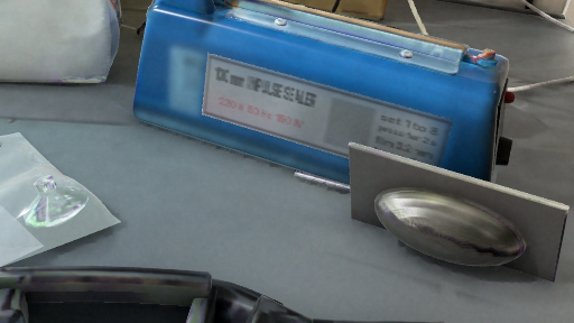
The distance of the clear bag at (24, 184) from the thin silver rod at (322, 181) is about 16 centimeters.
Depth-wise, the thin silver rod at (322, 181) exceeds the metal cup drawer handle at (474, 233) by 7 centimeters.
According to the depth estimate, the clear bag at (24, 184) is 31 centimeters from the camera.
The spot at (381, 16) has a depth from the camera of 62 centimeters.
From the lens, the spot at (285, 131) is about 37 centimeters away.
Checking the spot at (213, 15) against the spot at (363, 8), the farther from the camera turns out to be the spot at (363, 8).
